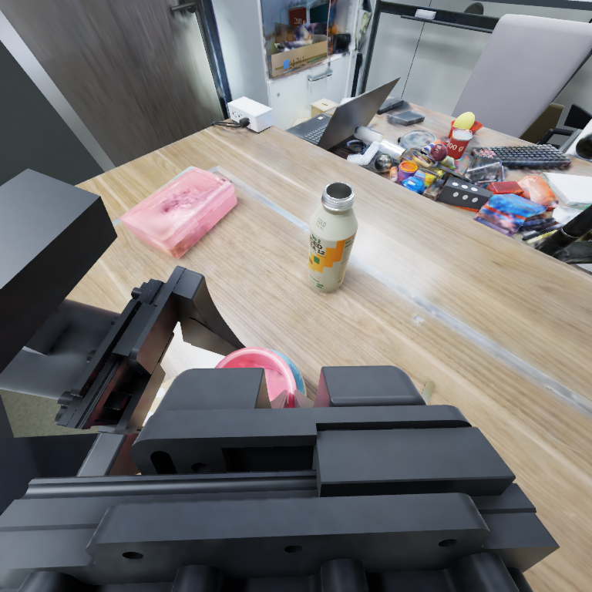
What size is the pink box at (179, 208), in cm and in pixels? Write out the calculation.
Physical span ≈ 20.8 cm
Edge pixels: (145, 241), (216, 175)
Span in pixels = √((216 − 145)² + (241 − 175)²) = 97 px
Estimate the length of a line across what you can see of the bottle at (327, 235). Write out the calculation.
Physical span ≈ 6.3 cm
Edge pixels: (309, 230), (353, 242)
Span in pixels = √((353 − 309)² + (242 − 230)²) = 46 px
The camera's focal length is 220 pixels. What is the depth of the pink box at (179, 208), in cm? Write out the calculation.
Depth = focal length × physical span / span in pixels = 220 × 20.8 / 97 = 47.2 cm
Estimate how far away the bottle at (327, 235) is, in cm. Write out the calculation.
Depth = focal length × physical span / span in pixels = 220 × 6.3 / 46 = 30.1 cm
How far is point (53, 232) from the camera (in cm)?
7.9
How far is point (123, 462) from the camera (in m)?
0.100
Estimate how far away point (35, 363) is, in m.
0.114
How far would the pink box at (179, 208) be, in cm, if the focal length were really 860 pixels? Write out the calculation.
Depth = focal length × physical span / span in pixels = 860 × 20.8 / 97 = 184.4 cm
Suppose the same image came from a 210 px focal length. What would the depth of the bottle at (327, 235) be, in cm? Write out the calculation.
Depth = focal length × physical span / span in pixels = 210 × 6.3 / 46 = 28.8 cm
